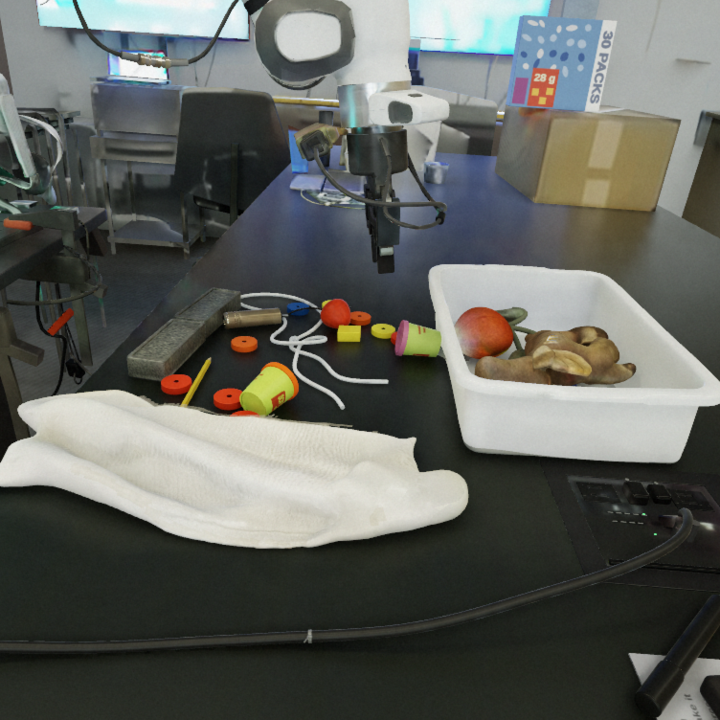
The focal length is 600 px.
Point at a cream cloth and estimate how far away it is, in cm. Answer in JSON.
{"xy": [277, 468], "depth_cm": 54.4}
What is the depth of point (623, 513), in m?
0.565
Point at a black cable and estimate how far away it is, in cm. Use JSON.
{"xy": [532, 596], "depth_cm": 42.6}
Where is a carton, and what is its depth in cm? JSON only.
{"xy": [605, 149], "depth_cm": 175.3}
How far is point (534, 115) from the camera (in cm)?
186.1
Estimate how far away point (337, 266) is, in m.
1.169
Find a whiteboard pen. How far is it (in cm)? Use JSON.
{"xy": [686, 649], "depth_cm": 41.5}
